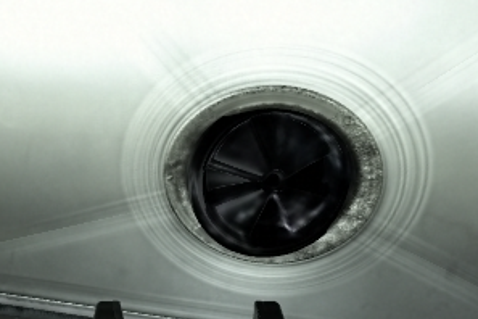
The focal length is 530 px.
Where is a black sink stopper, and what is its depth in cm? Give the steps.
Location: (306, 165)
Edges: (186, 182), (349, 182)
Size in the image = 349 - 186 = 163 px
True size: about 8.9 cm
Distance = focal length * true size / size in the image = 530 * 8.9 / 163 = 28.9 cm
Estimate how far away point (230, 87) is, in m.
0.254
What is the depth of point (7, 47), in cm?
25.6
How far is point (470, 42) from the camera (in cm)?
22.7
